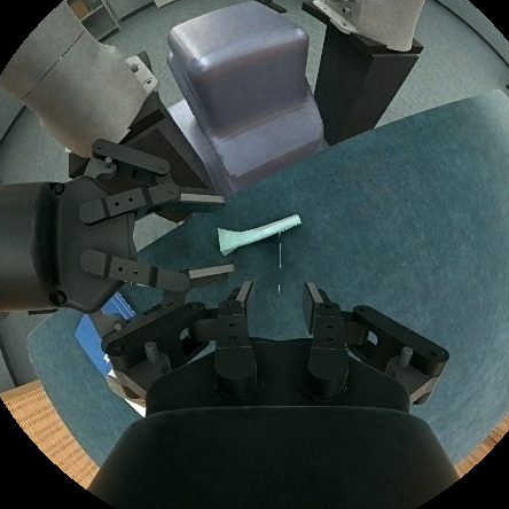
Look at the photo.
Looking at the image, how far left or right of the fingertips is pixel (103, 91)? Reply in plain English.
It's 19.5cm left.
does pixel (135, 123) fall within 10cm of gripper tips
No
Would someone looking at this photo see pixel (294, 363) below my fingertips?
Yes.
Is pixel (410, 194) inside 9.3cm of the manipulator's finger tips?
No
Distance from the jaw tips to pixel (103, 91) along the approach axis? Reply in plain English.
2.3cm.
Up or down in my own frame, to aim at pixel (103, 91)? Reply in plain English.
I'd say up.
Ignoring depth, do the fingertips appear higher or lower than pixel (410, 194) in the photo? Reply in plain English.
In the photo, the fingertips appear lower than pixel (410, 194).
